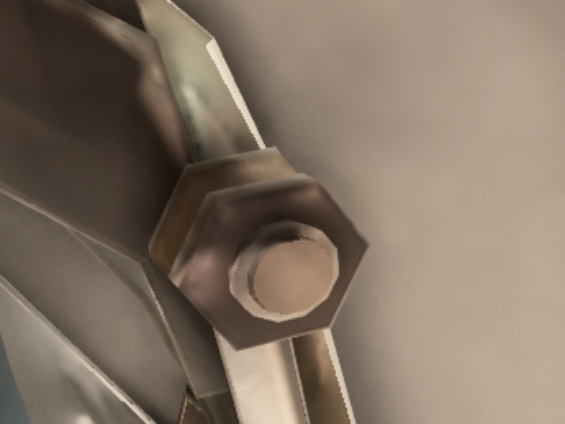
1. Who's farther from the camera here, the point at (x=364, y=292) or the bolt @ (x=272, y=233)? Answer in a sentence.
For the point at (x=364, y=292) versus the bolt @ (x=272, y=233), the deeper object is the point at (x=364, y=292).
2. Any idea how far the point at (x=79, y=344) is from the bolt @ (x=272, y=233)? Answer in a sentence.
The distance separating the point at (x=79, y=344) and the bolt @ (x=272, y=233) is roughly 1.8 inches.
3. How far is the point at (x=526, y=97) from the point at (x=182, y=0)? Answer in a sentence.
The point at (x=526, y=97) and the point at (x=182, y=0) sit about 1.5 inches from each other.
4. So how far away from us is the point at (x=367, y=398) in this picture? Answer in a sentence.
The depth of the point at (x=367, y=398) is 5.6 inches.
